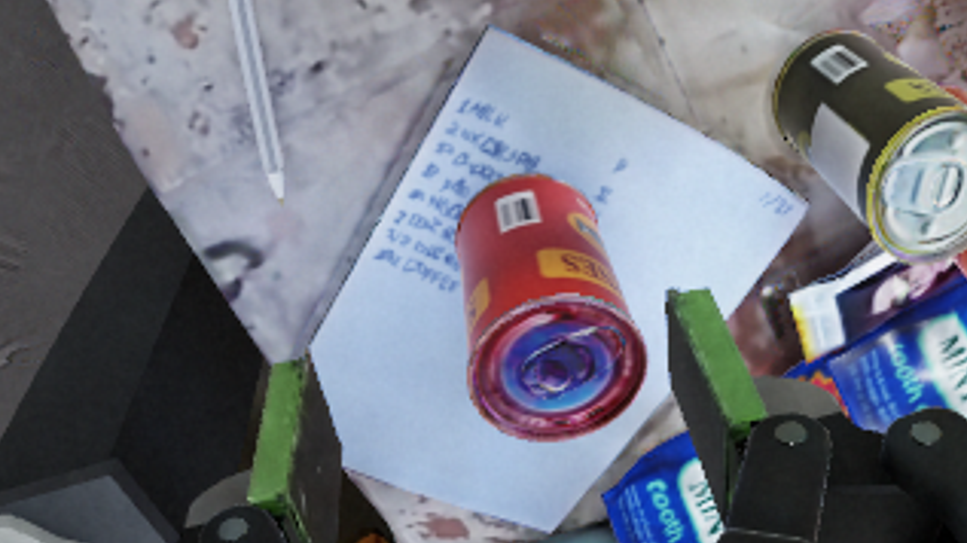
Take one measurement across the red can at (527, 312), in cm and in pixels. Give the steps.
Physical size ≈ 5.0 cm
Edges: (467, 336), (618, 277)
Apparent size = √((618 - 467)² + (336 - 277)²) = 162 px
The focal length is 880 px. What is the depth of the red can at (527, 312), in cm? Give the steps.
Depth = focal length × physical size / apparent size = 880 × 5.0 / 162 = 27.2 cm
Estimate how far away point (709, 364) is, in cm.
13.3
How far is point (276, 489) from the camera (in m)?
0.123
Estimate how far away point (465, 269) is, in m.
0.295
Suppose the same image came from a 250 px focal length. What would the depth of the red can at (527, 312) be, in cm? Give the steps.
Depth = focal length × physical size / apparent size = 250 × 5.0 / 162 = 7.7 cm
